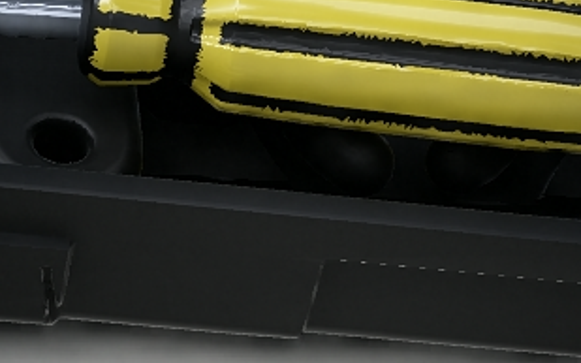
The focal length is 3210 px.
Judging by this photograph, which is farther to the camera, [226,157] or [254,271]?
[226,157]

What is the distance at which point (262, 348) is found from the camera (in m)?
0.479

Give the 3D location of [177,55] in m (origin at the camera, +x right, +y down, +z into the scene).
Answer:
(-0.017, -0.019, 0.472)

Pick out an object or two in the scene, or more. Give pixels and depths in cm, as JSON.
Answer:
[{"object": "large screwdriver", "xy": [326, 49], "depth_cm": 47.0}]

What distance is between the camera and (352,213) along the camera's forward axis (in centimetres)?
45.8

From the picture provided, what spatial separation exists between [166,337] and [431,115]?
0.051m

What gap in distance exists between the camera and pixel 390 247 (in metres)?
0.461

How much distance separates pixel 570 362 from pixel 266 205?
0.200 ft

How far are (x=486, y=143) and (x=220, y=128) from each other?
0.043 meters

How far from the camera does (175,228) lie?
1.499 feet

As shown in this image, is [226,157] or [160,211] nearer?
[160,211]

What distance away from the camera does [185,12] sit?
1.545 ft

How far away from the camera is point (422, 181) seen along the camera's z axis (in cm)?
50.1

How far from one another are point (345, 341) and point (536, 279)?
0.106 feet

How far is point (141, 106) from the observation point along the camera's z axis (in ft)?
1.635

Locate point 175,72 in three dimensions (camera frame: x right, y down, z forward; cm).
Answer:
(-1.7, -1.6, 47.4)

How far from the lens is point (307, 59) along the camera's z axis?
18.46 inches
